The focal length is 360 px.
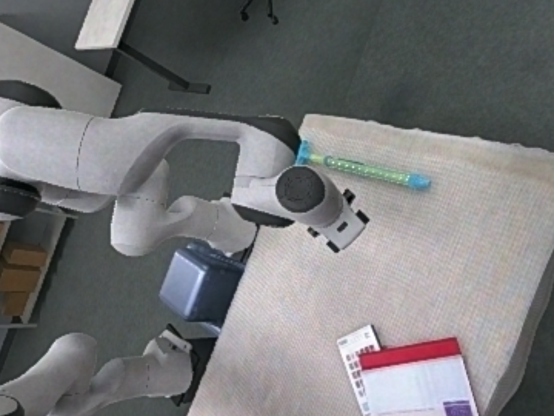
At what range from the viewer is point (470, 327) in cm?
65.1

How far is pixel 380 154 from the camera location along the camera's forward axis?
877mm

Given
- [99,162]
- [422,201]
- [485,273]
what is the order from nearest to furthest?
[99,162] < [485,273] < [422,201]

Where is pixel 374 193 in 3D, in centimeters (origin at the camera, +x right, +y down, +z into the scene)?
(25.8, -3.4, 86.2)

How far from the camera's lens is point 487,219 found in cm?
67.7

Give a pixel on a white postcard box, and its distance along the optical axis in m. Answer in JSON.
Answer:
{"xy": [368, 336], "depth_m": 0.764}

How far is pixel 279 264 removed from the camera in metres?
1.010

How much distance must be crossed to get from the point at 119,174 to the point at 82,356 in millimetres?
620

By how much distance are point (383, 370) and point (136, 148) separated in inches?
24.66

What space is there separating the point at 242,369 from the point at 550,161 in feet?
2.953

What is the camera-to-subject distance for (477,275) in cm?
66.4

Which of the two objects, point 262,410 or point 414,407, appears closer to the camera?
point 414,407

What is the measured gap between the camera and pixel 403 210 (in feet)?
2.625

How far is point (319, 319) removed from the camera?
0.879 m

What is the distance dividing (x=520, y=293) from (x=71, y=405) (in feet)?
3.385

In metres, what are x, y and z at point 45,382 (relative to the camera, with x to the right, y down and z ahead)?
(-0.492, 0.387, 0.825)

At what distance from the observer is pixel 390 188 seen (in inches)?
32.95
